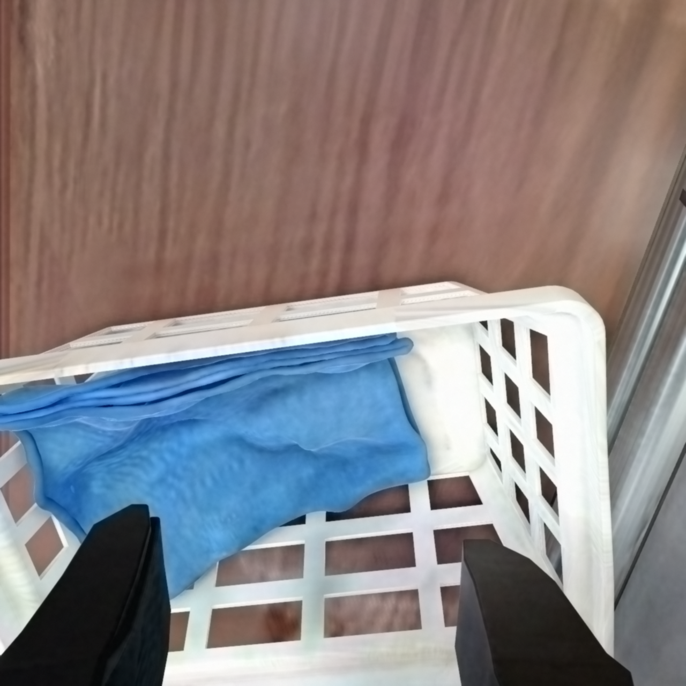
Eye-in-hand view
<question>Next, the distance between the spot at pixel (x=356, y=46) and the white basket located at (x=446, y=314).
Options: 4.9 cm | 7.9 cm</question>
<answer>7.9 cm</answer>
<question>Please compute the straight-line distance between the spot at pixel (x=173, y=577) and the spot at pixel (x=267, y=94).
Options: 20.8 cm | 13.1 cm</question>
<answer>13.1 cm</answer>
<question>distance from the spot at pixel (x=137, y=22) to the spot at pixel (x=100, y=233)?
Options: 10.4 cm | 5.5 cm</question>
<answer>5.5 cm</answer>
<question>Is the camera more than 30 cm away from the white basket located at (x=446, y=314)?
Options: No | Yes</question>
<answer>No</answer>
